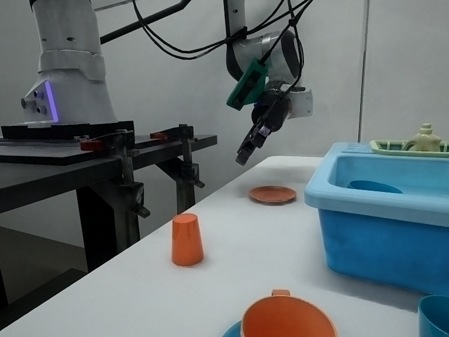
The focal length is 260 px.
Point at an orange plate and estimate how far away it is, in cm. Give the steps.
Location: (266, 191)
Edges: (248, 193), (296, 193)
Apparent span = 296 - 248 = 48 px
Real span: about 9.7 cm
Distance = focal length * real span / apparent span = 260 * 9.7 / 48 = 52.5 cm
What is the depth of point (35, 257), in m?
1.627
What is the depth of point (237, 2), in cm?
60.8
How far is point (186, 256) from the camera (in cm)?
31.3
